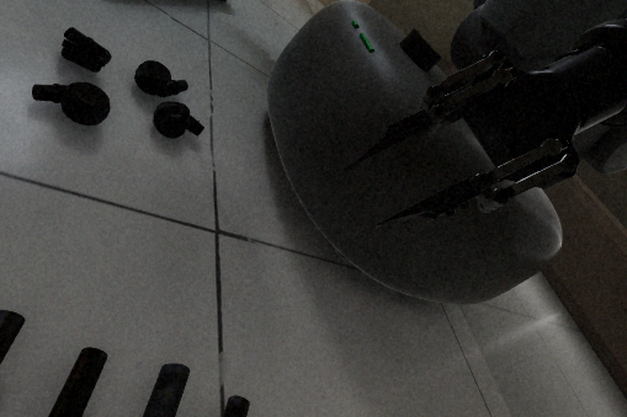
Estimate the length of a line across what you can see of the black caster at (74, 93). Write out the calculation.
Real size ≈ 3.5 cm
Edges: (64, 112), (81, 81)
Size in pixels = √((81 − 64)² + (112 − 81)²) = 35 px
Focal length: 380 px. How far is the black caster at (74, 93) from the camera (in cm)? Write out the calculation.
Distance from the camera = focal length × real size ÷ size in pixels = 380 × 3.5 ÷ 35 = 38.0 cm
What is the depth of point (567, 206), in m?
1.422
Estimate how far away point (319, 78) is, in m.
0.512
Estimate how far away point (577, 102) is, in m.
0.224
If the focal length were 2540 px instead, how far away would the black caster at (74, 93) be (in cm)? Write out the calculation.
Distance from the camera = focal length × real size ÷ size in pixels = 2540 × 3.5 ÷ 35 = 254.0 cm
